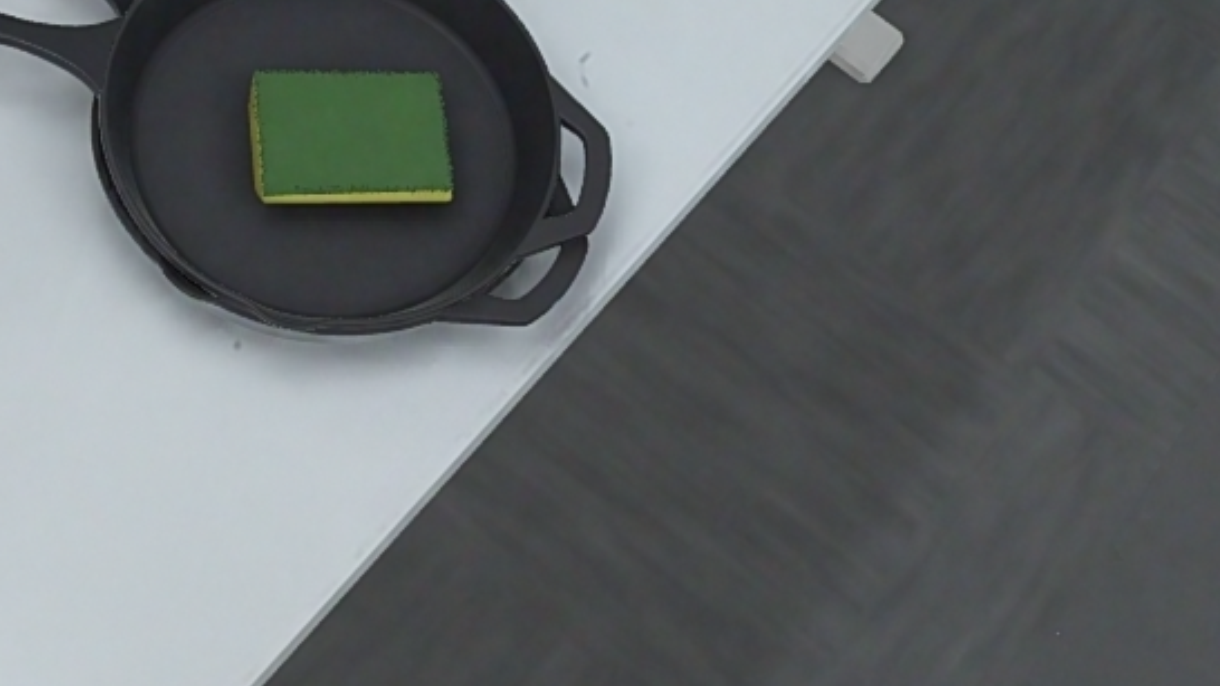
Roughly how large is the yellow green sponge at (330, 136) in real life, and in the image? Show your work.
True size ≈ 9.3 cm
Opposite edges: (250, 136), (446, 136)
Size in the image = 446 - 250 = 196 px
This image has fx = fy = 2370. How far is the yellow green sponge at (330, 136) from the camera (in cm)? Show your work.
Depth = focal length × true size / size in the image = 2370 × 9.3 / 196 = 112.5 cm
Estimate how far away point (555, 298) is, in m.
1.116
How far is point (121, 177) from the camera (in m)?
1.073
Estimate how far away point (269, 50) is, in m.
1.171
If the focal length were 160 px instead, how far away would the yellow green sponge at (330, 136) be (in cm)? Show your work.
Depth = focal length × true size / size in the image = 160 × 9.3 / 196 = 7.6 cm
